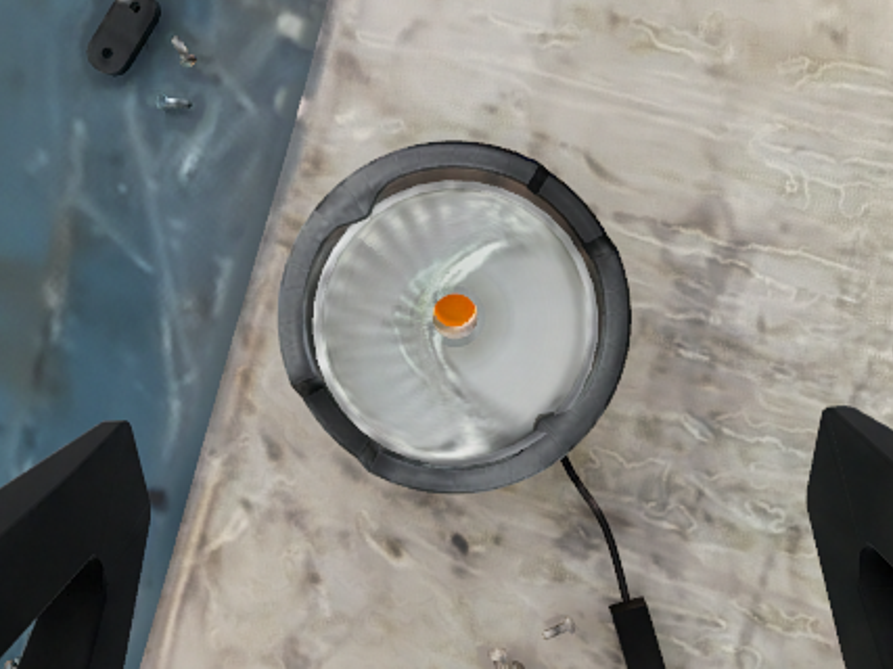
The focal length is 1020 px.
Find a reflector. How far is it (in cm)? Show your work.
Position in the image: (515, 366)
Edge pixels: (314, 323), (598, 323)
Apparent size = 598 - 314 = 284 px
Actual size ≈ 4.9 cm
Depth = focal length × actual size / apparent size = 1020 × 4.9 / 284 = 17.6 cm
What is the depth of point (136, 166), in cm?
23.6
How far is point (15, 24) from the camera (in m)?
0.236
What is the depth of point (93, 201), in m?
0.236
